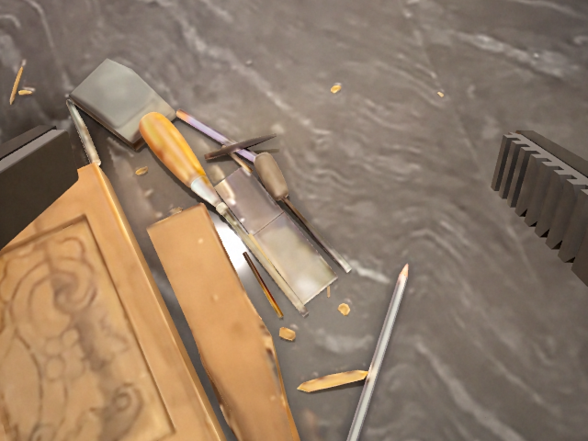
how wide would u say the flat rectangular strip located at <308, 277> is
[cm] Best guess: 3.8cm.
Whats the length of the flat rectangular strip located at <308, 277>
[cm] I make the flat rectangular strip located at <308, 277> about 14.4cm.
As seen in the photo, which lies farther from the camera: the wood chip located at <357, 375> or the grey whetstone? It's the grey whetstone.
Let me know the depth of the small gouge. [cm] It's roughly 41.1cm from the lens.
